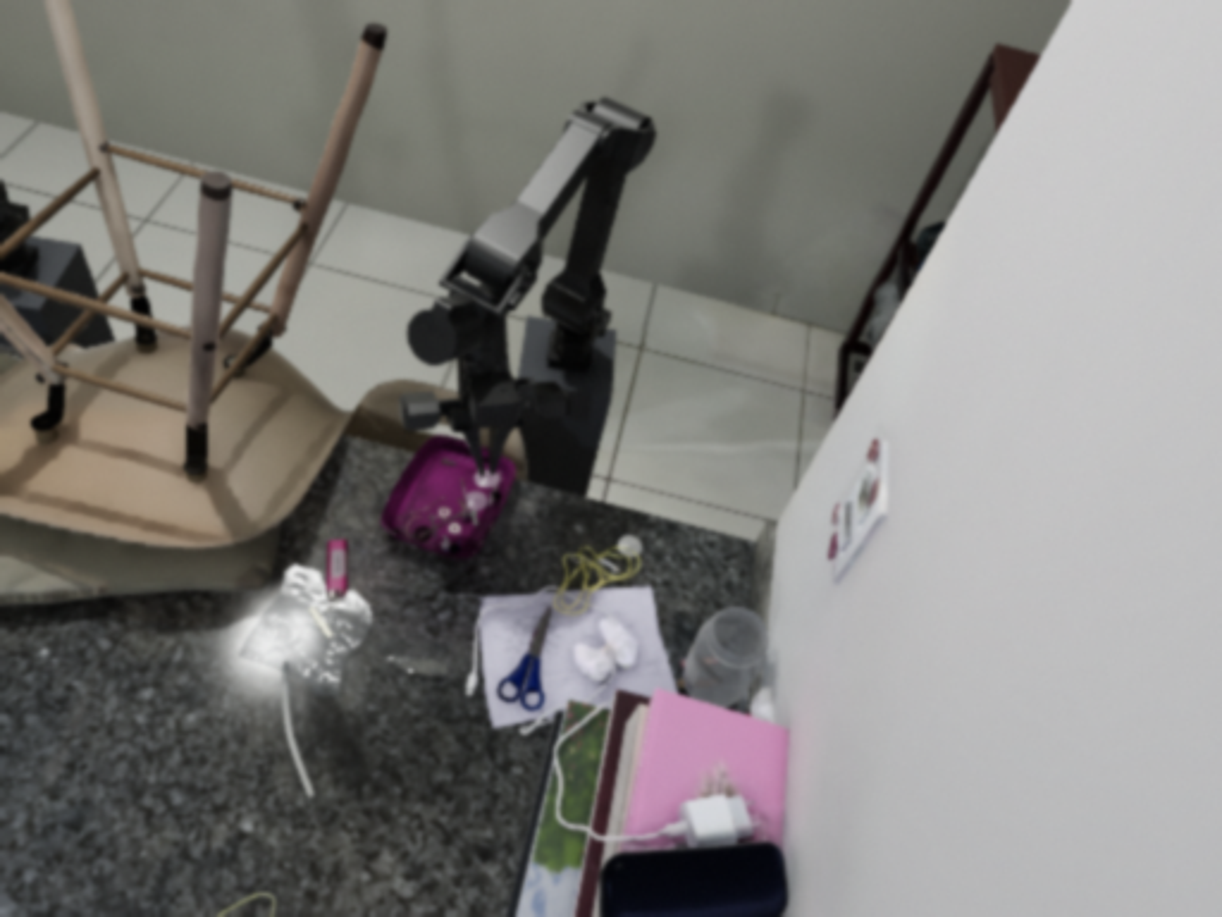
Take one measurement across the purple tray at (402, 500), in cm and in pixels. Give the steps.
Actual size ≈ 13.5 cm
Edges: (401, 473), (496, 521)
Apparent size = √((496 − 401)² + (521 − 473)²) = 106 px
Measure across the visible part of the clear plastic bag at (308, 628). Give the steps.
Actual size ≈ 10.9 cm
Edges: (267, 607), (350, 651)
Apparent size = √((350 − 267)² + (651 − 607)²) = 94 px
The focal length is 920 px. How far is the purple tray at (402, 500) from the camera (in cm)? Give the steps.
Distance from the camera = focal length × actual size / apparent size = 920 × 13.5 / 106 = 117.2 cm
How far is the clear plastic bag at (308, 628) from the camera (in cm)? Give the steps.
Distance from the camera = focal length × actual size / apparent size = 920 × 10.9 / 94 = 106.7 cm
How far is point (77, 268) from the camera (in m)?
1.359
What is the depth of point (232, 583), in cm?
104.1
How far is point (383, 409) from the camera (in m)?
1.265
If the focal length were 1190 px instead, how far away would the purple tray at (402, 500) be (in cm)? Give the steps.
Distance from the camera = focal length × actual size / apparent size = 1190 × 13.5 / 106 = 151.6 cm
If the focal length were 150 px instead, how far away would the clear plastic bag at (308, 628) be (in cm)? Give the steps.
Distance from the camera = focal length × actual size / apparent size = 150 × 10.9 / 94 = 17.4 cm
